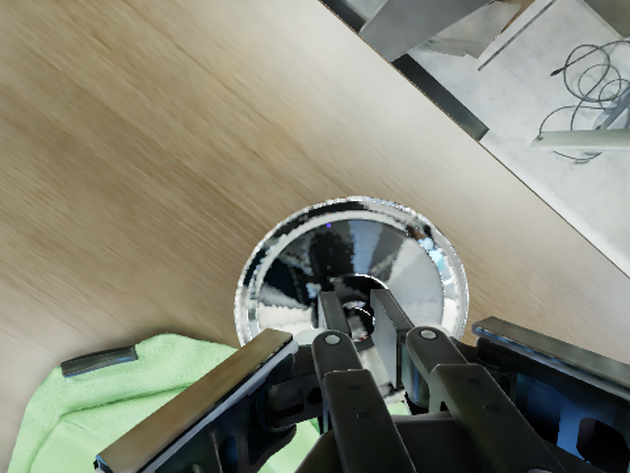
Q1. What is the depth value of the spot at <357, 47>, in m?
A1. About 0.209 m from the camera.

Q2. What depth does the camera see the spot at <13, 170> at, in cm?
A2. 20.6 cm, roughly.

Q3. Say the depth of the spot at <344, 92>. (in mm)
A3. Around 214 mm.

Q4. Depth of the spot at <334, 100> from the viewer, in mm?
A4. 214 mm from the camera.

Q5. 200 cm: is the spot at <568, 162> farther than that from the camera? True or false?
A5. false

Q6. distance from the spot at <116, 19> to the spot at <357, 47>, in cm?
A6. About 12.0 cm apart.

